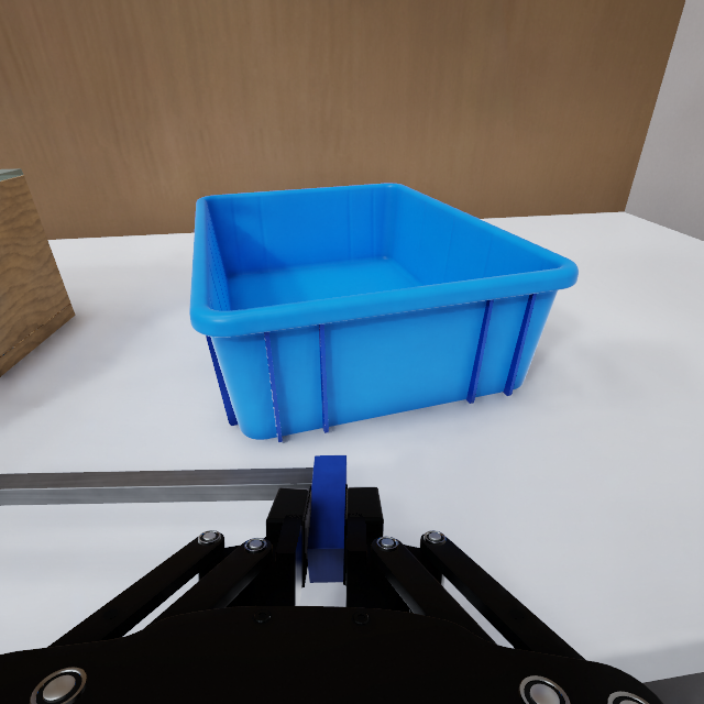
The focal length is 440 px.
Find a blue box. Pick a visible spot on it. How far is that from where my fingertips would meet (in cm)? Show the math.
Where the fingertips would meet: at (329, 504), depth ≈ 12.4 cm
Blue box: at (479, 307), depth ≈ 19.8 cm
Forward = object depth - fingertip depth = 19.8 - 12.4 = 7.4 cm
Right of the fingertips ≈ 6.3 cm
Down from the fingertips ≈ -6.3 cm
Distance = √(forward² + right² + down²) = √(7.4² + 6.3² + (-6.3)²) = 11.6 cm
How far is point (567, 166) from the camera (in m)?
0.543
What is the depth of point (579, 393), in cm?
23.6
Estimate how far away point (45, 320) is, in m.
0.296
